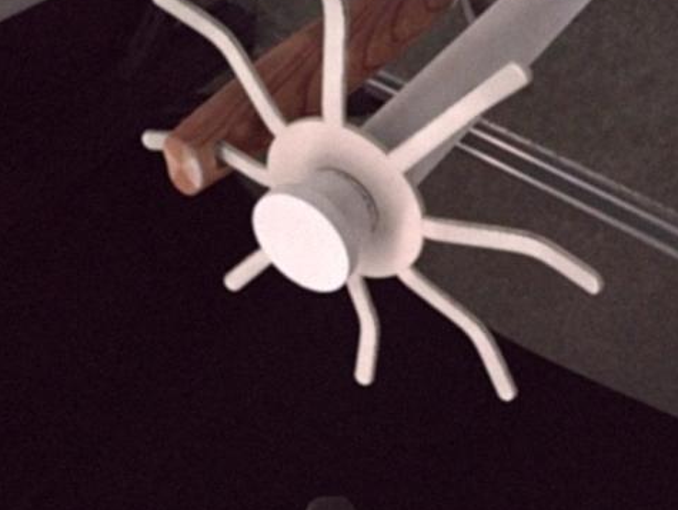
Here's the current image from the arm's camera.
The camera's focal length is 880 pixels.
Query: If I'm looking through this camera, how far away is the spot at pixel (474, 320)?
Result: 0.198 m
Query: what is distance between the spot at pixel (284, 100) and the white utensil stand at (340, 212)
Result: 0.059 m
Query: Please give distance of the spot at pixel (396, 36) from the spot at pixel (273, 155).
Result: 0.077 m
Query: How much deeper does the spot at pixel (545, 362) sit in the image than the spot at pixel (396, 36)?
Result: 1.466 m
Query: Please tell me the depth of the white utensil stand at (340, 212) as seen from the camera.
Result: 0.175 m
